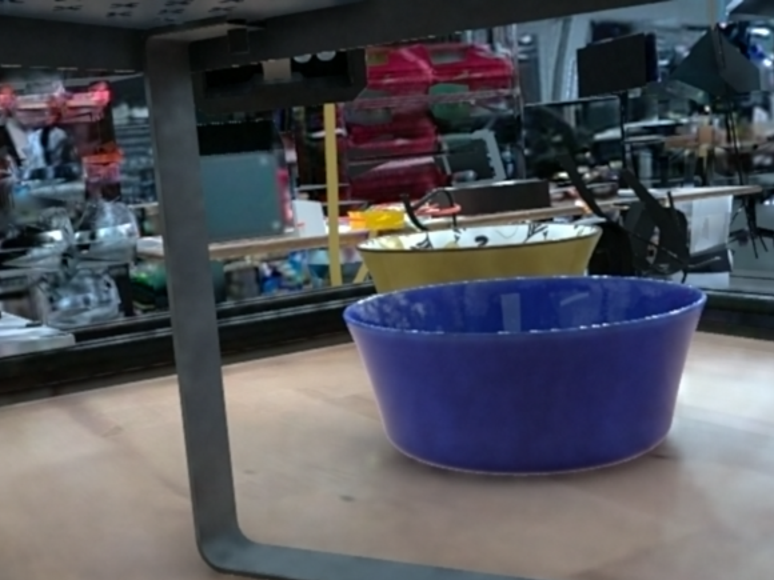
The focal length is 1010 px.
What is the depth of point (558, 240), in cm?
45.3
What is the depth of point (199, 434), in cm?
25.5
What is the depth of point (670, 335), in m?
0.300
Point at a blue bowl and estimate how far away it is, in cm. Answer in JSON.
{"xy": [503, 343], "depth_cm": 28.9}
